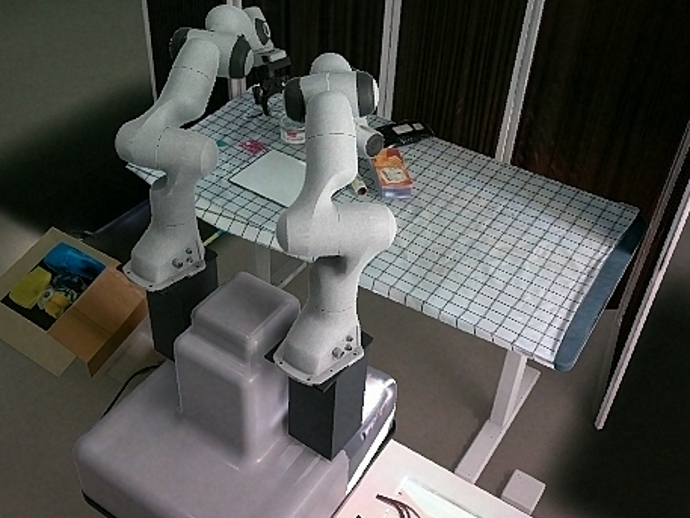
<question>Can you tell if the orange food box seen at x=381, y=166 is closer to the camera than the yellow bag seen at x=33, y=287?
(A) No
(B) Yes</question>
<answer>B</answer>
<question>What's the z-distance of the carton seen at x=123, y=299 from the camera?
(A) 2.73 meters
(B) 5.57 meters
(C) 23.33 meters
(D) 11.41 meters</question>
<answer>A</answer>
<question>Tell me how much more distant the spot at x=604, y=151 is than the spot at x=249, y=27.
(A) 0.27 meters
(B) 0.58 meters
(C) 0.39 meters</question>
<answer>C</answer>
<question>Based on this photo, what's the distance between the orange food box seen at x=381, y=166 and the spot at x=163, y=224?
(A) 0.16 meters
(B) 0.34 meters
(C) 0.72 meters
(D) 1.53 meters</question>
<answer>C</answer>
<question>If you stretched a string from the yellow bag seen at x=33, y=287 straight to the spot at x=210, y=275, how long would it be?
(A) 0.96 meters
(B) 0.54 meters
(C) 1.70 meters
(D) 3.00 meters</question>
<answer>A</answer>
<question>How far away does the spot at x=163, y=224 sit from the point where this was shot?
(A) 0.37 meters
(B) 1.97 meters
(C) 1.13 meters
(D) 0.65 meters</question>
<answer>B</answer>
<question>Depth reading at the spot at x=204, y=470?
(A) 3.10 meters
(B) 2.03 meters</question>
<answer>B</answer>
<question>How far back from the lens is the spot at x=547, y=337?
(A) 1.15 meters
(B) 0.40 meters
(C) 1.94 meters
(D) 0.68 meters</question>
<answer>C</answer>
